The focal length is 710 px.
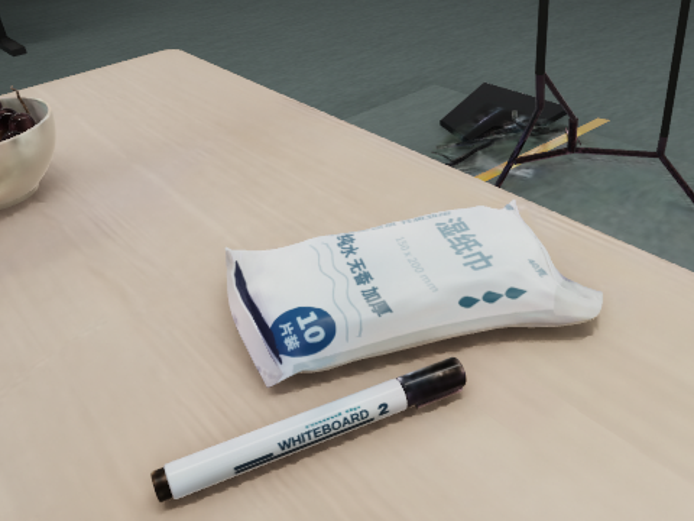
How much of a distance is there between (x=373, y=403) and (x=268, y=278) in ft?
0.329

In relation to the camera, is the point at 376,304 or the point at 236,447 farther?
the point at 376,304

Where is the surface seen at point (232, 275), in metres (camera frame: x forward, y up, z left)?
(0.399, -0.009, 0.065)

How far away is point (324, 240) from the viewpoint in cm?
38.8

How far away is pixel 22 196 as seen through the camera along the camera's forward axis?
1.792 feet

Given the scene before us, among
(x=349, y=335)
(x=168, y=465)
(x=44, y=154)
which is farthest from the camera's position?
(x=44, y=154)

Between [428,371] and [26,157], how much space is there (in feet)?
1.154

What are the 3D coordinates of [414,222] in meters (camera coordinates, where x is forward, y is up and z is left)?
(0.401, 0.022, -0.038)

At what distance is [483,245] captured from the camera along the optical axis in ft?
1.226

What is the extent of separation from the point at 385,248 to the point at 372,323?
0.169ft

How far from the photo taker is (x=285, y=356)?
1.135 ft

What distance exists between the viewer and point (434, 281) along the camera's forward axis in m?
0.356

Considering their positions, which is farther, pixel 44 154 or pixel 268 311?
pixel 44 154

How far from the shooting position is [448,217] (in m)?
0.398

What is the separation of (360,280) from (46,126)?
304 millimetres

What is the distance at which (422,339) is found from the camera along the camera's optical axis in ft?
1.144

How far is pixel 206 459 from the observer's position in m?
0.293
